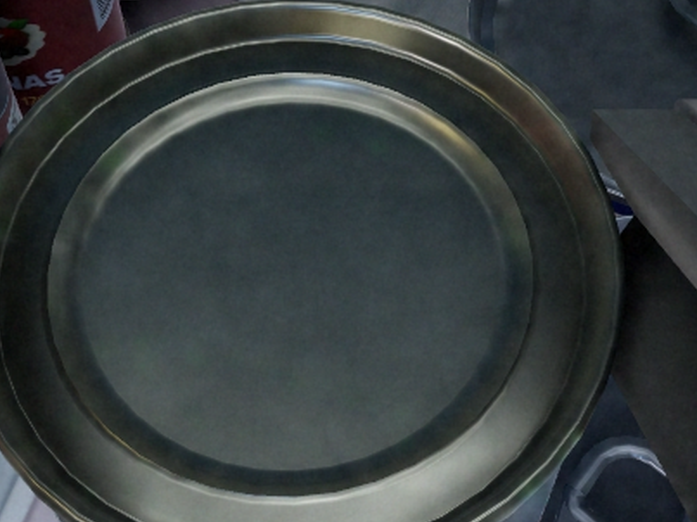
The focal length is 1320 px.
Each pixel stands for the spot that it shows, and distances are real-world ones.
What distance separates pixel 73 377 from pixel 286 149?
1.11 inches

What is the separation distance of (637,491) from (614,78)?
0.282 feet

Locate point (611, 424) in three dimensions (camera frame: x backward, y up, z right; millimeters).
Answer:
(-224, -28, 45)

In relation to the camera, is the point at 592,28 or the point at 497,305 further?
the point at 592,28

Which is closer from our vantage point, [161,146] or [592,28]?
[161,146]

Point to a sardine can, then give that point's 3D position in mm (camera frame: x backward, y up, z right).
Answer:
(237, 417), at (-105, -12, -9)

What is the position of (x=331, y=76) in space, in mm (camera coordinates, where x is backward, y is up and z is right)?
(-120, 17, -2)

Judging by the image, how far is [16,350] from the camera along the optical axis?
107 mm

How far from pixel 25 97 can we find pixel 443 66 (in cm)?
27.7

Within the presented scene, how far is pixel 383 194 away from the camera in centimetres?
11.5

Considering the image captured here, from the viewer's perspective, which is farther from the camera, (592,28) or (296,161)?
(592,28)

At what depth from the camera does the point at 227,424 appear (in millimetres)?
104

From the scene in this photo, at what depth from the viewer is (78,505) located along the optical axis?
0.098 metres

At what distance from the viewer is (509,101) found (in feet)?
0.387

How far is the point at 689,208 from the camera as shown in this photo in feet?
0.282

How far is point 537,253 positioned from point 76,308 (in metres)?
0.039

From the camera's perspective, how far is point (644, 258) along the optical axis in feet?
0.366

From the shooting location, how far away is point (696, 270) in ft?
0.295
